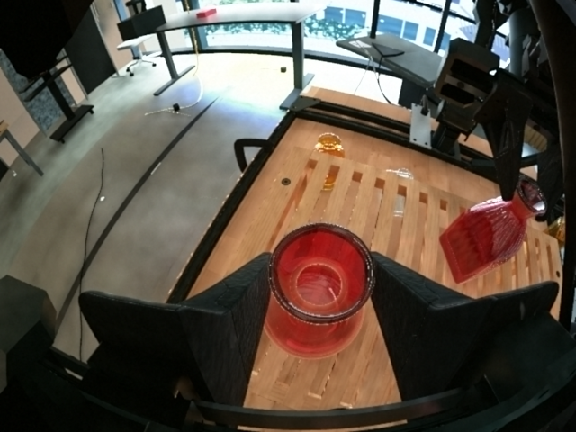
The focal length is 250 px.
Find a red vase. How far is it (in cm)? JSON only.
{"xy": [309, 274], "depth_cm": 19.1}
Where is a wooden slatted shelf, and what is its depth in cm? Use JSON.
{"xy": [268, 220], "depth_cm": 23.4}
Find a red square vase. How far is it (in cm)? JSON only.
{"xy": [479, 252], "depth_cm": 15.2}
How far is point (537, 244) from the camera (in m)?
0.201
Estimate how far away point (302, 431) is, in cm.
24.9
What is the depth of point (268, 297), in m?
0.097
